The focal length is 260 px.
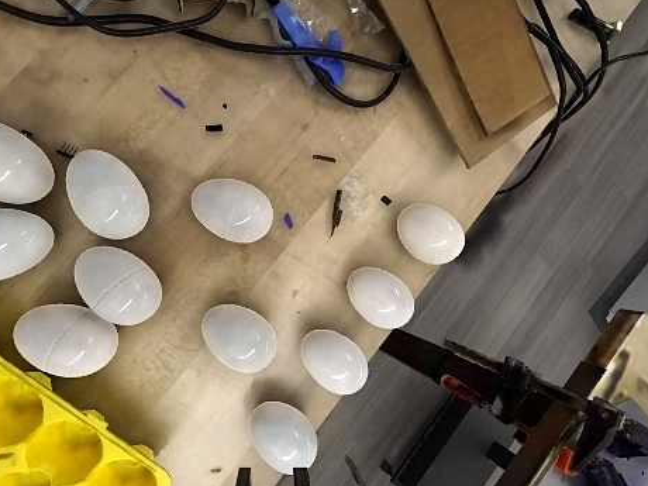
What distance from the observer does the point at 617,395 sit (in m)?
0.43

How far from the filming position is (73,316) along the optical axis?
0.458 ft

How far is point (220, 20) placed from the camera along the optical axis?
21.9 centimetres

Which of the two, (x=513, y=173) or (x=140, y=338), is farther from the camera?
(x=513, y=173)

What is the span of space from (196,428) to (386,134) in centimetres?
31.8

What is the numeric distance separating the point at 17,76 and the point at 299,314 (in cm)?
27.9

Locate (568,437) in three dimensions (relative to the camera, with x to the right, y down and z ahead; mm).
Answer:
(305, 259, 389)

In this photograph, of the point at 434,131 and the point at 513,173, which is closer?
the point at 434,131

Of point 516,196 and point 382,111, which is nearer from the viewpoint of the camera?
point 382,111

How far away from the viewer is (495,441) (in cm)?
137.3

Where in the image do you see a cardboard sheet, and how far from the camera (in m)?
(489, 79), 0.278 m

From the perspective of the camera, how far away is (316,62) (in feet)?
0.78

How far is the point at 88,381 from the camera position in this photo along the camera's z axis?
0.16 metres

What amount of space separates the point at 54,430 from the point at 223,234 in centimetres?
18.7

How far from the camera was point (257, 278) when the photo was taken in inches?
8.71

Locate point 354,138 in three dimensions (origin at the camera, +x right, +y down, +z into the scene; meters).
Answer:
(0.020, -0.093, 0.263)

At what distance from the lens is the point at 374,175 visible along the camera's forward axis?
0.27 meters

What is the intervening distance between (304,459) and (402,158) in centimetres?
27.7
